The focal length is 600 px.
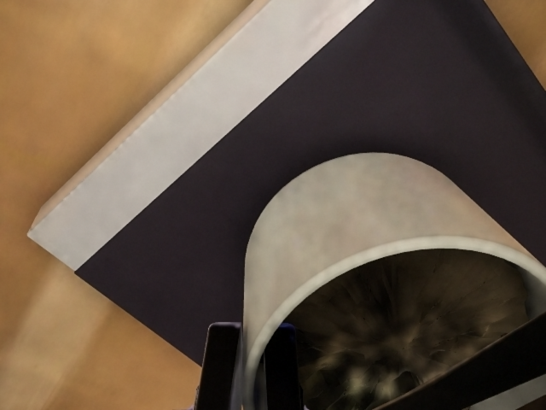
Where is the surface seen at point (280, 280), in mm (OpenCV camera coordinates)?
(2, 17, 137)

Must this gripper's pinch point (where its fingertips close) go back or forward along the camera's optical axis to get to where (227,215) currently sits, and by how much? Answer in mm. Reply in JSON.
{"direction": "forward", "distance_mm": 39}

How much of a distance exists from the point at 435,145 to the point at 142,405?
0.535ft

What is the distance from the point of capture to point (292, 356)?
13.8 cm

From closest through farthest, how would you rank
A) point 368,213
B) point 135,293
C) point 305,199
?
1. point 368,213
2. point 305,199
3. point 135,293

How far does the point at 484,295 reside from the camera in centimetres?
15.3

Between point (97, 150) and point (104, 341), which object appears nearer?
point (97, 150)

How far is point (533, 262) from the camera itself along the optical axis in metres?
0.13

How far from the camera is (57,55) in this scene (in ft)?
0.61

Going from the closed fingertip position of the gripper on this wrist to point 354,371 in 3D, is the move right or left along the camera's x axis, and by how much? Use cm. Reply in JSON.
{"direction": "right", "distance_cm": 2.7}

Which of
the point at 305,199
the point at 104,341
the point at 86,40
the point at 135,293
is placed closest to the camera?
the point at 305,199

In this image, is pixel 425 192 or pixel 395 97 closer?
pixel 425 192

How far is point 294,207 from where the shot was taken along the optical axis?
0.16m

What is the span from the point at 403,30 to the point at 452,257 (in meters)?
0.07

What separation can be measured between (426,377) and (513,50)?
0.10 meters

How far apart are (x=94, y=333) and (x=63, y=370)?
0.076 feet

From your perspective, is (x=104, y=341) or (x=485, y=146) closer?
(x=485, y=146)

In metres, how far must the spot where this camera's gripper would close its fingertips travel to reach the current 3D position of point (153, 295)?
0.06

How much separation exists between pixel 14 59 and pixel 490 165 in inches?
5.97

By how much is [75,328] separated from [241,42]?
0.435 ft

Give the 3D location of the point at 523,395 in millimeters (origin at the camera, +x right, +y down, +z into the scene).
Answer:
(67, 51, 162)

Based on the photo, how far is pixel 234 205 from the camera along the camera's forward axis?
19.1 centimetres

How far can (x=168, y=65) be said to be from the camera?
18.9 cm

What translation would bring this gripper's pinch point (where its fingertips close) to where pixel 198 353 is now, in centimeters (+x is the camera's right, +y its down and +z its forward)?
(-2.2, 1.6, 6.4)

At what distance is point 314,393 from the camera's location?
164 mm

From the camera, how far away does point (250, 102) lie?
176mm

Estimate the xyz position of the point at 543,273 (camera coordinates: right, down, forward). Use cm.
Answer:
(5.9, 1.5, 13.1)
